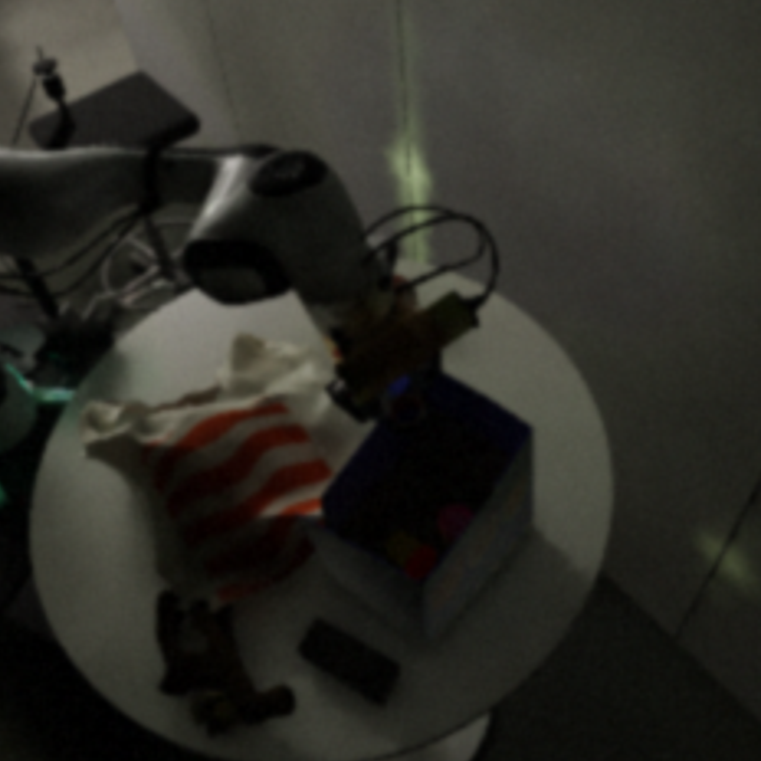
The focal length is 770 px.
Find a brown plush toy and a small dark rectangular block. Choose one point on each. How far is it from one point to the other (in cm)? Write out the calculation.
Brown plush toy: at (231, 693), depth ~ 94.9 cm
Small dark rectangular block: at (378, 670), depth ~ 95.7 cm
Difference across the image ~ 18.5 cm
Depth difference = 95.7 - 94.9 = 0.8 cm
Straight-line distance = sqrt(difference across the image**2 + depth difference**2) = sqrt(18.5**2 + 0.8**2) = 18.5 cm
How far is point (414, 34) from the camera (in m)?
1.57
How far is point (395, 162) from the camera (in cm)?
190.6
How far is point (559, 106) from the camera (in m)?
1.32
